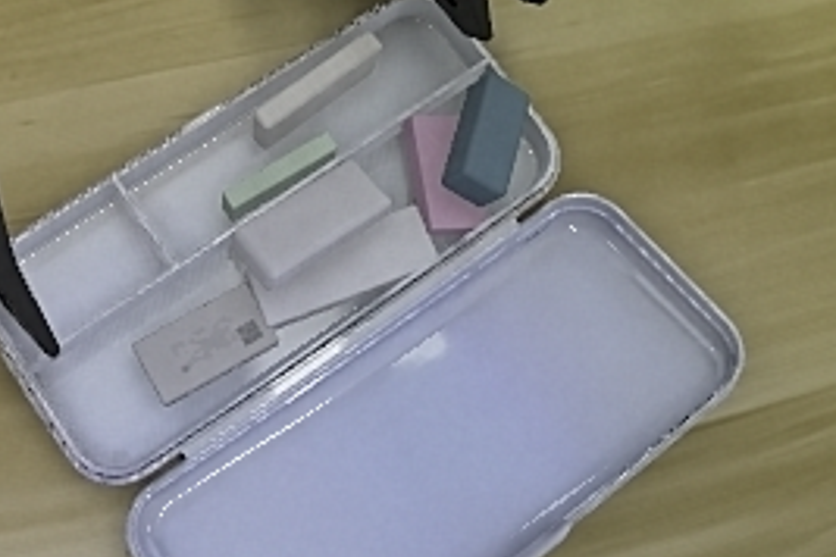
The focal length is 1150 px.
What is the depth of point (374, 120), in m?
0.413
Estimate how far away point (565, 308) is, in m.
0.387
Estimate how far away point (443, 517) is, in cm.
35.0
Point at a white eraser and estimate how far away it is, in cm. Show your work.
Position in the image: (223, 330)
Endpoints: (147, 376), (262, 313)
Size in the image = √((262 - 147)² + (376 - 313)²) = 131 px
Real size ≈ 4.3 cm
Depth = focal length · real size / size in the image = 1150 · 4.3 / 131 = 37.7 cm
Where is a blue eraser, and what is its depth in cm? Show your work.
Position in the image: (480, 120)
Endpoints: (469, 200), (505, 78)
Size in the image = √((505 - 469)² + (200 - 78)²) = 127 px
Real size ≈ 4.6 cm
Depth = focal length · real size / size in the image = 1150 · 4.6 / 127 = 41.7 cm
